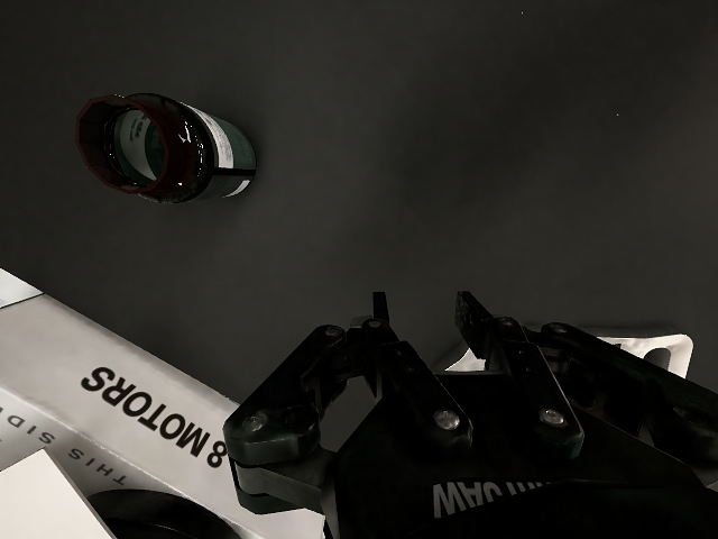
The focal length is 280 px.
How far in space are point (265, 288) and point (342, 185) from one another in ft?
0.44

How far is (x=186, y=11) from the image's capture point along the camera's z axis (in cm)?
22.0

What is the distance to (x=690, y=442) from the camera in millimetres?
67

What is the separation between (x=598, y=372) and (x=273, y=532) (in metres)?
0.36

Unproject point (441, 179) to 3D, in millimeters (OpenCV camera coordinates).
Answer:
(77, -84, 258)

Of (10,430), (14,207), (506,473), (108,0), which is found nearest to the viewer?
(506,473)

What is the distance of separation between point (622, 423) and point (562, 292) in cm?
24.1

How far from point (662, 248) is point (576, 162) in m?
0.13

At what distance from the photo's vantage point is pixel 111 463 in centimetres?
25.2

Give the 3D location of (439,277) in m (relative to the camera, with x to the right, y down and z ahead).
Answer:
(0.084, 0.009, 0.289)

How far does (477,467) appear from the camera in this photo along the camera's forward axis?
6.1cm

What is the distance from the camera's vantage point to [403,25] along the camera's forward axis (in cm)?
22.2

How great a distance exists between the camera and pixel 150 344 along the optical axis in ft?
1.04

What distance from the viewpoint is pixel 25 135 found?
9.77 inches

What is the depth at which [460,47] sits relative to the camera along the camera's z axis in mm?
226

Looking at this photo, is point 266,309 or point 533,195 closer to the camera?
point 533,195

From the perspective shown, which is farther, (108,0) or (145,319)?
(145,319)
